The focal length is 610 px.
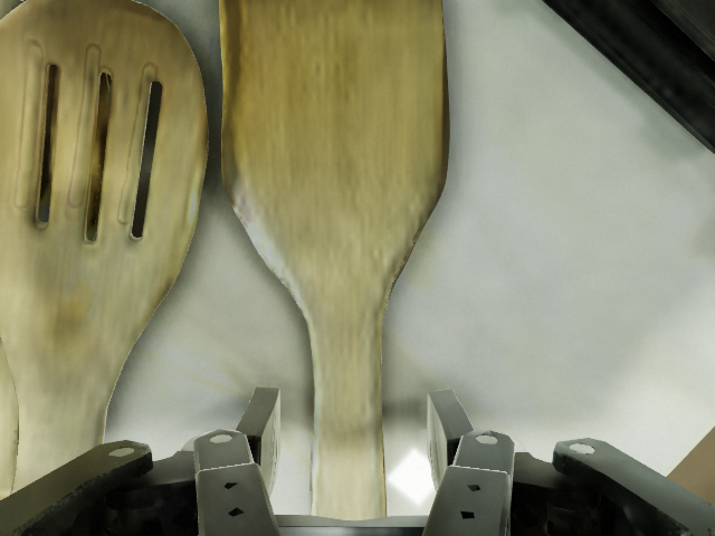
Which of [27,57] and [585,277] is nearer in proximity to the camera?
[27,57]

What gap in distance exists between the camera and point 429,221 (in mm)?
179

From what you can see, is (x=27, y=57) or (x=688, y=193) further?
(x=688, y=193)

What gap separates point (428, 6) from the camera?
0.537ft

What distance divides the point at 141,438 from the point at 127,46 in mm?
114

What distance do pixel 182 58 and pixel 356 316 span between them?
3.33 inches

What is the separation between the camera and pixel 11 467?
18.2 centimetres

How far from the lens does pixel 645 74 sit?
17.2 centimetres

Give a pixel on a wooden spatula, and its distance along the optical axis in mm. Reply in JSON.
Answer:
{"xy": [364, 131], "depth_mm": 170}

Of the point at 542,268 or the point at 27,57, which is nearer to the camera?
the point at 27,57

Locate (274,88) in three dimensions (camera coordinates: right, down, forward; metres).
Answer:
(-0.023, -0.049, 0.167)

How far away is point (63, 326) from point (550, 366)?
0.467 ft

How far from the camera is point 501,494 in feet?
0.333

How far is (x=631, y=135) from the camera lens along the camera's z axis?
0.177 meters

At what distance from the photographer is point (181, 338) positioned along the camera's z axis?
0.183 meters

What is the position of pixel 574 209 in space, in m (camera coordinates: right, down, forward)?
(0.064, -0.017, 0.179)

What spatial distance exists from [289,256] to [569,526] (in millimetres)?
98

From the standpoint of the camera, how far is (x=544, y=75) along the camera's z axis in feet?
0.571
